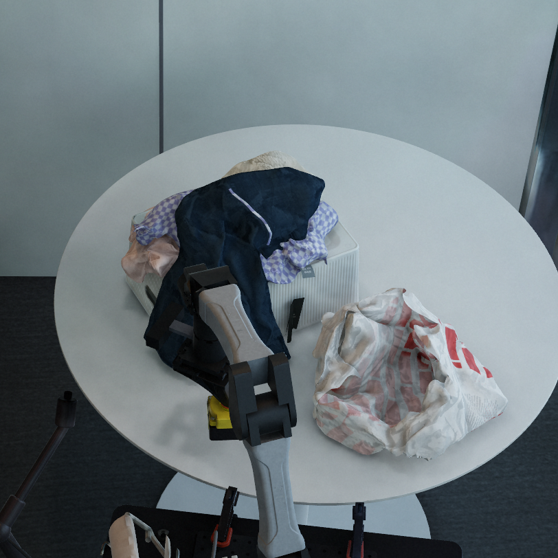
Tell me by how much the spot at pixel 319,97 is farther from the camera than the purple checkered cloth at 277,264. (in feet) Digits only.
3.1
Tell me by how much the spot at pixel 464,147 is farther from the camera than the white bag at 451,394. (in feet) Digits only.
4.0
Tell me by how much the spot at pixel 269,135 is farther from the camera than the spot at pixel 416,481. (in feet) Digits only.
2.0
Tell me by how much the spot at pixel 371,23 is farther from the camera than the spot at pixel 115,360. (in feet) Digits only.
2.4
Distance of the spot at pixel 472,236 from the lens? (in feet) Digits only.
11.2
What distance is there between the white bag at 451,394 and the purple checkered cloth at 277,264? (in feet) Digits only.
1.3
Estimate, in the real 3D scene, the distance from the spot at pixel 416,481 to the spot at pixel 371,23. (in feet) Digits only.
4.3
How long would a straight line from the spot at pixel 319,97 to the spot at pixel 472,236 be? (in feet) Digits only.
2.5
